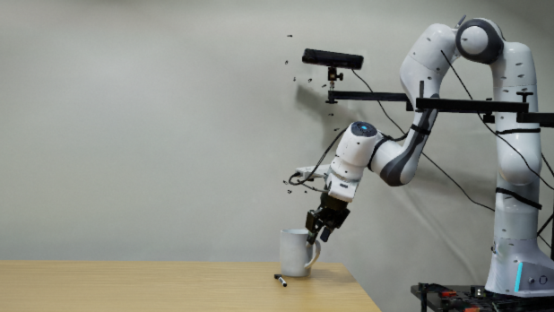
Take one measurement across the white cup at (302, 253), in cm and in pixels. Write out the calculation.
Physical size ~ 11.0 cm
Opposite edges: (280, 253), (320, 253)
Size in pixels = 320 - 280 = 40 px
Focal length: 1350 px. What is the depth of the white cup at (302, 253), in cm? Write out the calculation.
Distance = focal length * physical size / size in pixels = 1350 * 11.0 / 40 = 371.2 cm
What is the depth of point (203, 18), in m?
3.85
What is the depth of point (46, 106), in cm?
381.4
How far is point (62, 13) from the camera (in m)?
3.79
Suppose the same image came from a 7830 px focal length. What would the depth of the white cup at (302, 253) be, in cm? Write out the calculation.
Distance = focal length * physical size / size in pixels = 7830 * 11.0 / 40 = 2153.2 cm
